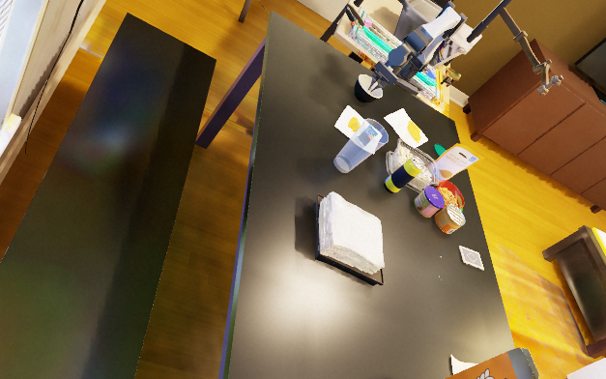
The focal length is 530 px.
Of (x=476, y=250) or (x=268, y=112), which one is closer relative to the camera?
(x=268, y=112)

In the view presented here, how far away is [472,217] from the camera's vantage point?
1951mm

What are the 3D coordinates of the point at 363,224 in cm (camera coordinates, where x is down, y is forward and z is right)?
(9.5, 141.2, 16.4)

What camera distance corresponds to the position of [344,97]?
6.310ft

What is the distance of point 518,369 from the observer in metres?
1.086

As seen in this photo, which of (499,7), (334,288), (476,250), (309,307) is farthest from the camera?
(499,7)

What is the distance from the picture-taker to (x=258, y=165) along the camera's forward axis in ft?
4.752

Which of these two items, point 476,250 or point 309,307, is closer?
point 309,307

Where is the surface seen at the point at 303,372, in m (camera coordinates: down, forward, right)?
(0.396, 1.149, 0.001)

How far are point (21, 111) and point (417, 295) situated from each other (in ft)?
4.516

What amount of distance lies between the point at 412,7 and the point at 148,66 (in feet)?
4.061

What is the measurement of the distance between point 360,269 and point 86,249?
69.5 cm

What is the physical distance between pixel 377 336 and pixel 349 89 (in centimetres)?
98.9

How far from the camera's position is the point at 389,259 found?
5.030 feet

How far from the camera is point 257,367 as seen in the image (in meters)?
1.095

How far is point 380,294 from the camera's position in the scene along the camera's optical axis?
1.428m

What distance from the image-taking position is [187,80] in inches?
76.11

